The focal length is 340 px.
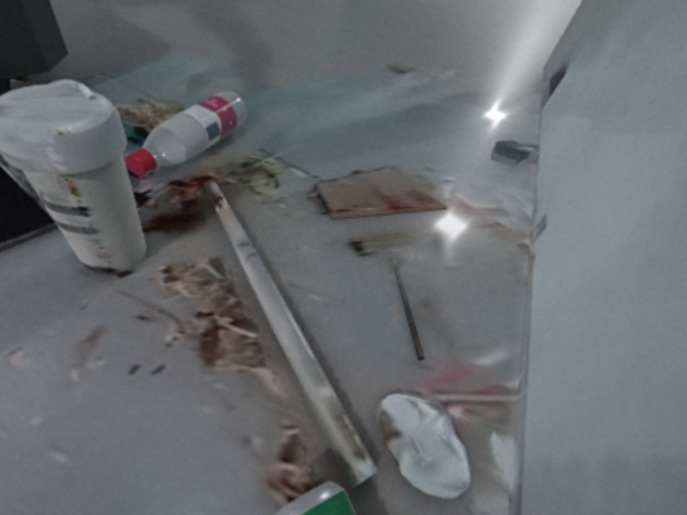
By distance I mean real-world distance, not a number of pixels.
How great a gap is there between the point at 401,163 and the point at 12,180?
0.606 metres

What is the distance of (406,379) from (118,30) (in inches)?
41.87

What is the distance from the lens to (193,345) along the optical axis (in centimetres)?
35.7

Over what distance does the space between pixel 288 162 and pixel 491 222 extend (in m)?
0.378

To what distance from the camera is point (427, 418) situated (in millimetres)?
327

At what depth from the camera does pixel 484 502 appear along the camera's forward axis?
313 mm

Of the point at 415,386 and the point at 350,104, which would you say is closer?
the point at 415,386

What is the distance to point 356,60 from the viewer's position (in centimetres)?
103.8

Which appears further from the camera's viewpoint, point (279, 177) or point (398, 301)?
point (279, 177)

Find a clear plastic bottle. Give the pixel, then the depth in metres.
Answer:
(205, 130), 0.542 metres

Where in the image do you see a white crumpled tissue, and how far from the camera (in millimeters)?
[416, 452], 302 millimeters

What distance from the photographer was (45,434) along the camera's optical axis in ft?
0.934

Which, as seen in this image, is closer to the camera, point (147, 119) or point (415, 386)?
point (415, 386)

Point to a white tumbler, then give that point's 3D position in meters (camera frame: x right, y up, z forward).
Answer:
(89, 211), at (-0.238, 0.045, 0.321)

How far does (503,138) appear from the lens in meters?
0.856

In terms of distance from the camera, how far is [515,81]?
1207 mm

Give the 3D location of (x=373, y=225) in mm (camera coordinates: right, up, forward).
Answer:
(51, 53, 538)

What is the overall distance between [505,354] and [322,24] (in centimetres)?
129.1

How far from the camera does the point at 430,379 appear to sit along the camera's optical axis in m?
0.383

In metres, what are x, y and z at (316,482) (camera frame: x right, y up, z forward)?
(-0.021, -0.193, 0.299)
